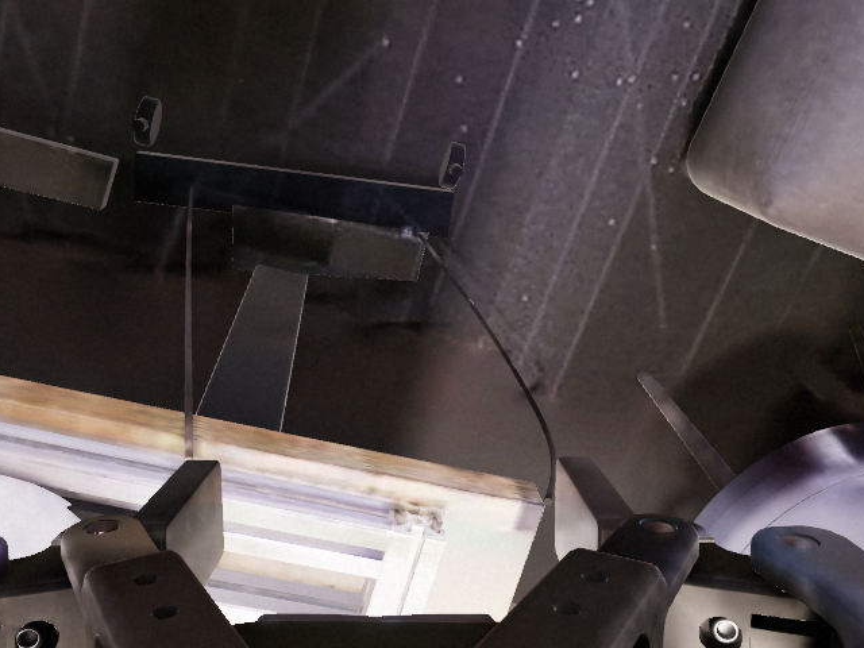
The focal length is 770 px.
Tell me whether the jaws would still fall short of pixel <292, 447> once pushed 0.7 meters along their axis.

no

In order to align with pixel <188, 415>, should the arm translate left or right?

In the photo, pixel <188, 415> is found to the left of the gripper.

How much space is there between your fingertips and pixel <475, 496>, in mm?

The distance separating pixel <475, 496> from the fingertips is 338 millimeters.

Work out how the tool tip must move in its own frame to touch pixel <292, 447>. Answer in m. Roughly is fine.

Using the gripper's own axes, the move from the fingertips to pixel <292, 447> is 0.07 meters to the left, 0.08 meters down and 0.31 meters forward.

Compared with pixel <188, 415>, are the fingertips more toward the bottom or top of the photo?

The fingertips are closer to the bottom edge than pixel <188, 415>.

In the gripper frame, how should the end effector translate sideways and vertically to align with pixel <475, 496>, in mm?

To line the gripper up with pixel <475, 496> in its own frame, it should move 48 millimeters to the right and 118 millimeters down.

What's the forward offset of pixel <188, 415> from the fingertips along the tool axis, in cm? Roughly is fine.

Looking down the gripper's axis, the fingertips are behind pixel <188, 415> by 31 centimeters.

